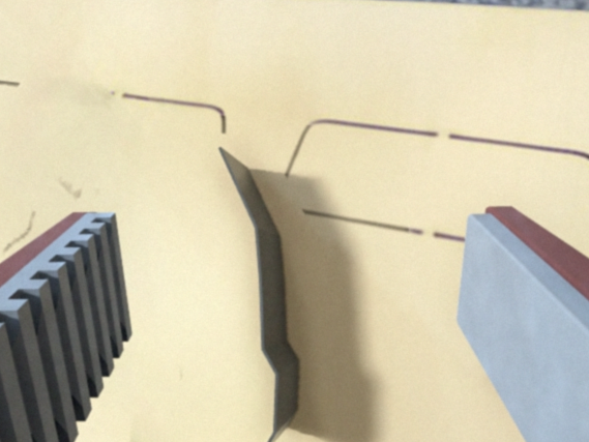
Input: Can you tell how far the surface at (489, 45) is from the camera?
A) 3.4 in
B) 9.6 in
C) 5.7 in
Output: C
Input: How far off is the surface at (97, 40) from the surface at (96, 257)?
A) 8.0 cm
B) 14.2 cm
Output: B
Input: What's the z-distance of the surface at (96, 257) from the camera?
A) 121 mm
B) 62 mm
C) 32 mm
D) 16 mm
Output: B
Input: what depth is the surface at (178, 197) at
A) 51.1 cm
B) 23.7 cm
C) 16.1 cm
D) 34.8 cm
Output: C
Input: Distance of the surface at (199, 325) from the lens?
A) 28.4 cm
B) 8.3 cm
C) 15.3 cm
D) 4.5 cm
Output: C
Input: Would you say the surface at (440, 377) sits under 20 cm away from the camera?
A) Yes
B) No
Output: A
